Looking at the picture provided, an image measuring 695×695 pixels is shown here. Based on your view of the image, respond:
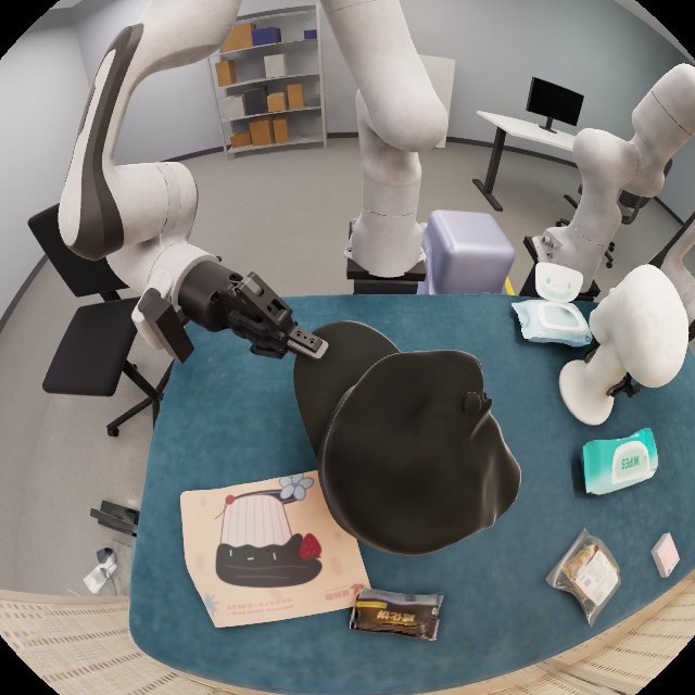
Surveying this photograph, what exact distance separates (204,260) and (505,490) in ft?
1.295

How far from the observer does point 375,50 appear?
286 millimetres

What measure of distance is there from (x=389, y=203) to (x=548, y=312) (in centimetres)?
38.2

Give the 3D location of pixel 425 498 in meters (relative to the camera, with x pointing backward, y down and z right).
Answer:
(-0.185, 0.100, 0.051)

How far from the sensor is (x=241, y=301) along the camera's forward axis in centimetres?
29.7

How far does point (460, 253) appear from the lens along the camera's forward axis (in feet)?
2.282

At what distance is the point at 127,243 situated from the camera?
0.883 ft

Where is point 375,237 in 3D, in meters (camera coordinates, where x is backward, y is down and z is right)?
(-0.582, -0.216, 0.054)

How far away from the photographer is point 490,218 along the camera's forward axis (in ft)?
2.534

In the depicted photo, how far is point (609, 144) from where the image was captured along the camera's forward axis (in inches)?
13.63

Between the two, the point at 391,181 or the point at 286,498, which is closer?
the point at 286,498

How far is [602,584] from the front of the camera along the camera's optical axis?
24.6 centimetres

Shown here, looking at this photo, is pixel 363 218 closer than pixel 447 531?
No

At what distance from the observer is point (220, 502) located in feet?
1.289

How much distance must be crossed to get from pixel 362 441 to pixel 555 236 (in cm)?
76.0

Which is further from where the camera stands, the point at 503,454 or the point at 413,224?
the point at 413,224

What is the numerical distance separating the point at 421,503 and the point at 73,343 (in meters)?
1.365
